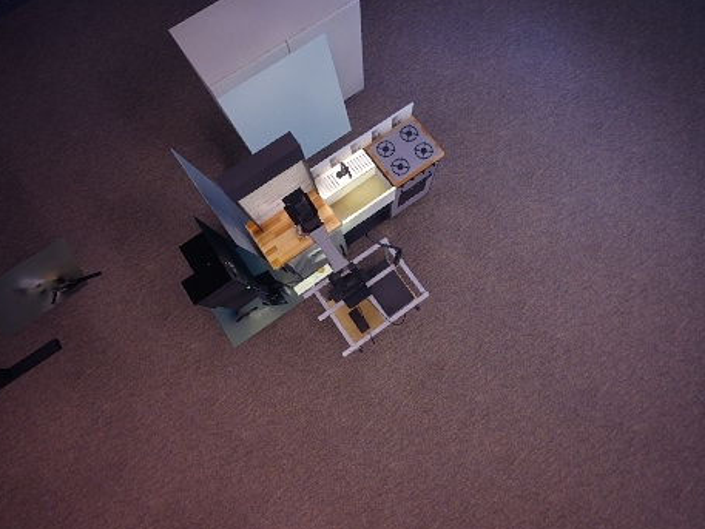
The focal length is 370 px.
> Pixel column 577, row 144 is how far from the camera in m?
Maybe 2.4 metres.
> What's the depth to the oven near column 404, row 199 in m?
2.2 metres, roughly.
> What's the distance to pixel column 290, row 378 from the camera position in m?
Around 2.2 metres.
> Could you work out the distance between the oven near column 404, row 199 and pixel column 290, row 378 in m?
About 1.2 metres apart.
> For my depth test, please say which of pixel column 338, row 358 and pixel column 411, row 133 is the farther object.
Pixel column 338, row 358 is the farther one.
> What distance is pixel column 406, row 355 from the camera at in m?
Estimated at 2.1 metres.
